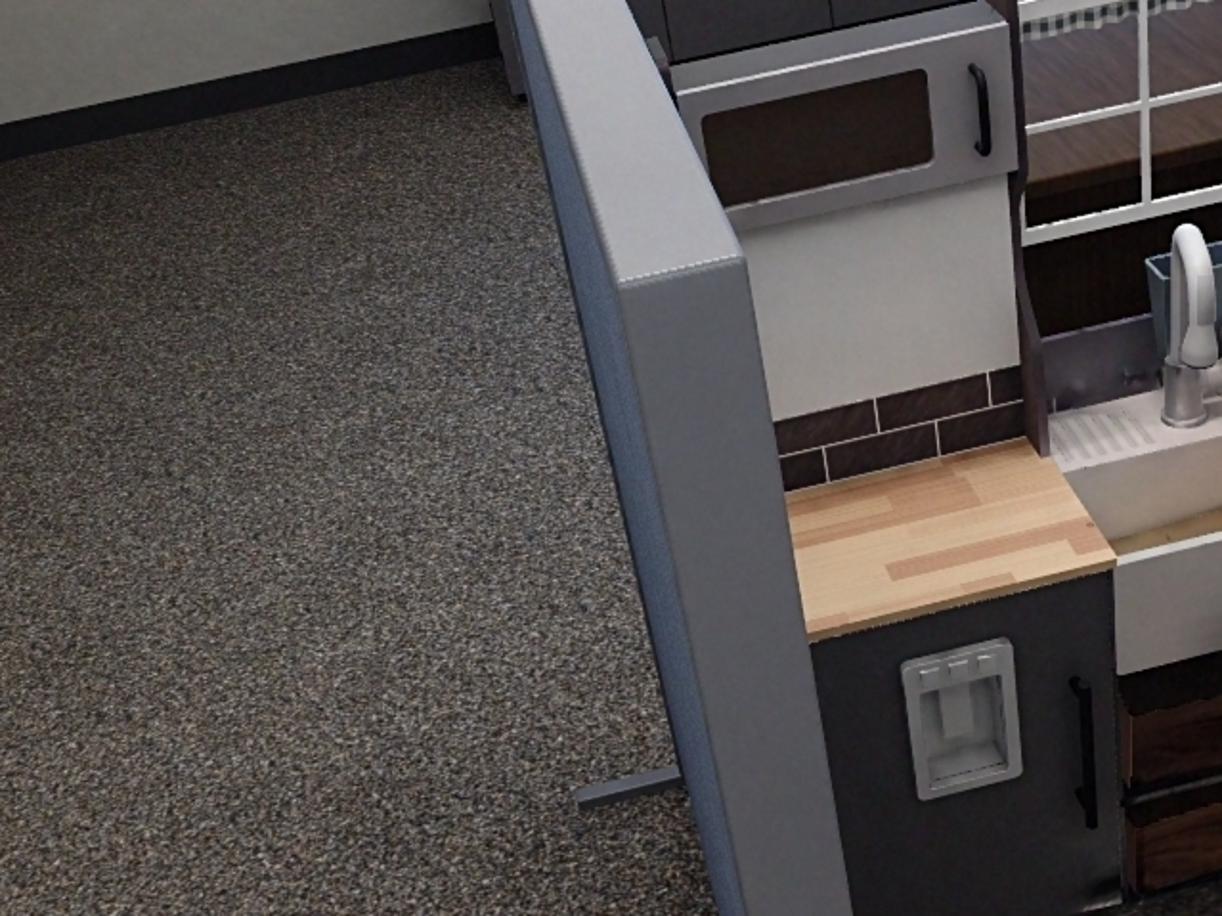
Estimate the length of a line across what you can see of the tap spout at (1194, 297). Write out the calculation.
True size ~ 14.6 cm
Edge pixels: (1194, 226), (1194, 368)
Size in pixels = 368 - 226 = 142 px
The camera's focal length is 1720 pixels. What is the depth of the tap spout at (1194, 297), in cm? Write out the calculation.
Depth = focal length * true size / size in pixels = 1720 * 14.6 / 142 = 176.8 cm
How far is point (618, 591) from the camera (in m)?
2.669
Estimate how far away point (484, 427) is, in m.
3.151
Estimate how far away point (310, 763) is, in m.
2.436
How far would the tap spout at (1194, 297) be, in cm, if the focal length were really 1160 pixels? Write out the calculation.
Depth = focal length * true size / size in pixels = 1160 * 14.6 / 142 = 119.3 cm
